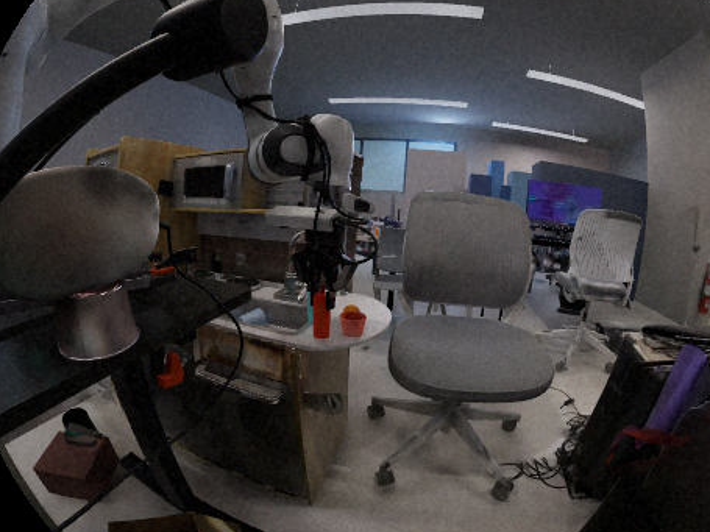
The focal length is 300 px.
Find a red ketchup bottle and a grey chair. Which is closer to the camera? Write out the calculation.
Red ketchup bottle: at (320, 301), depth: about 54.1 cm
Grey chair: at (442, 266), depth: about 101.3 cm
Comparison: 54.1 < 101.3
Answer: red ketchup bottle
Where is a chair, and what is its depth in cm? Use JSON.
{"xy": [604, 250], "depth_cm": 141.6}
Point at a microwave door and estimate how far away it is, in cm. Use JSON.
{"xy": [222, 173], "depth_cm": 77.7}
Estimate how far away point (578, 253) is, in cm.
150.7
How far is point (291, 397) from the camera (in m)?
0.57
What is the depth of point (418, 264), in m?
0.99
